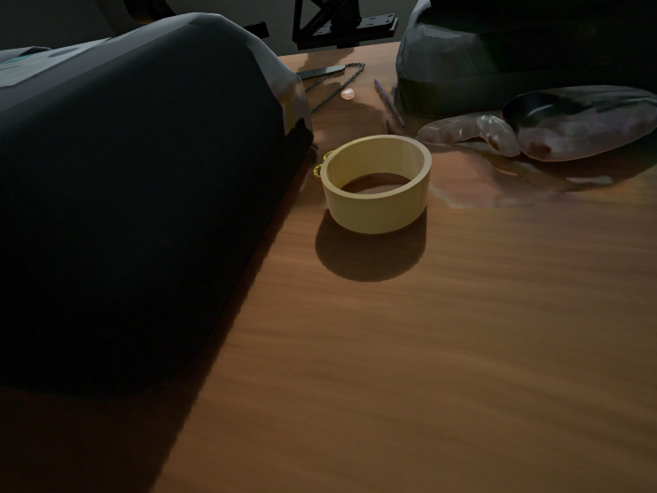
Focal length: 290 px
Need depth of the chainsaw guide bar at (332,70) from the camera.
0.480 metres

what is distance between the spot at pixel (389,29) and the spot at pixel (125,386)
0.708 metres

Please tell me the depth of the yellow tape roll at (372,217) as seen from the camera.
0.225 metres

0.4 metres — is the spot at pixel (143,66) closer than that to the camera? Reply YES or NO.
YES

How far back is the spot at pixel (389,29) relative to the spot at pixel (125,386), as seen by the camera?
0.435 metres

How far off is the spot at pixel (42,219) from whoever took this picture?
0.117 metres

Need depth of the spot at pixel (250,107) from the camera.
0.218 metres

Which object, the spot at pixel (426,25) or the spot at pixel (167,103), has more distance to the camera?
The spot at pixel (426,25)

